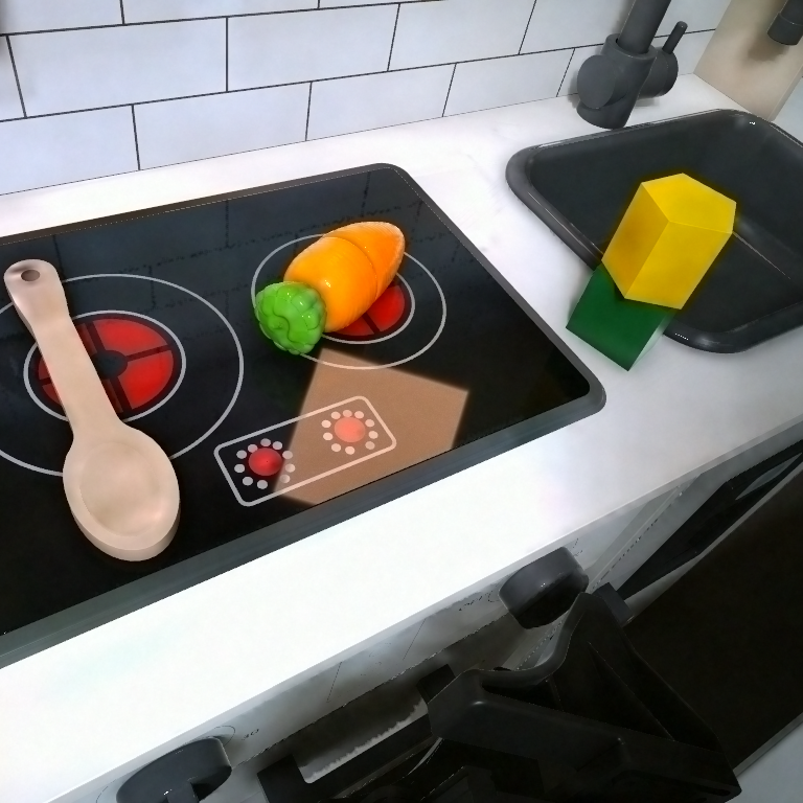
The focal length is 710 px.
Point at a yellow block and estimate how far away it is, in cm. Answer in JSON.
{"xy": [652, 236], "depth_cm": 28.2}
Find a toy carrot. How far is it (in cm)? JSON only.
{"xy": [368, 237], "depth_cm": 30.3}
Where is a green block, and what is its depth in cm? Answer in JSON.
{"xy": [613, 323], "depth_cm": 32.3}
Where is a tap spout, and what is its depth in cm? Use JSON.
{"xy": [646, 20], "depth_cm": 42.9}
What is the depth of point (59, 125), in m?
0.334
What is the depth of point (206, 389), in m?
0.283
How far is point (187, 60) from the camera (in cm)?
34.2
